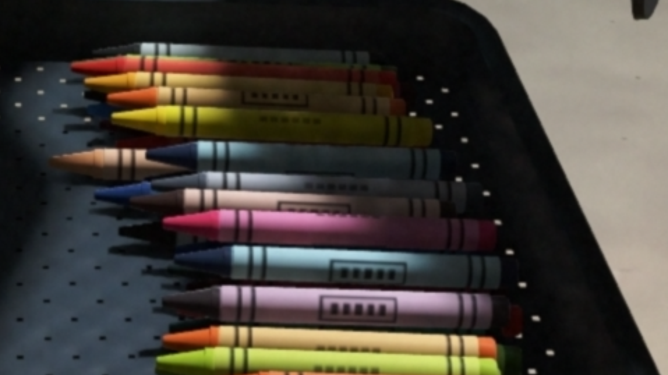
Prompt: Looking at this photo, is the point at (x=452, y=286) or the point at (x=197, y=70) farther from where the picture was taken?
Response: The point at (x=197, y=70).

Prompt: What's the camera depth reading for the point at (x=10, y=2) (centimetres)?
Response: 60.3 cm.

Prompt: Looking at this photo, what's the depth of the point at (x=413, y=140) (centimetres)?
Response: 56.4 cm.

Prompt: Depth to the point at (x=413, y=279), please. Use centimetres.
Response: 50.0 cm.

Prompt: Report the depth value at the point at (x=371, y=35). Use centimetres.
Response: 62.4 cm.

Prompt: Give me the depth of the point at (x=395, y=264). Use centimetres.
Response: 49.9 cm.

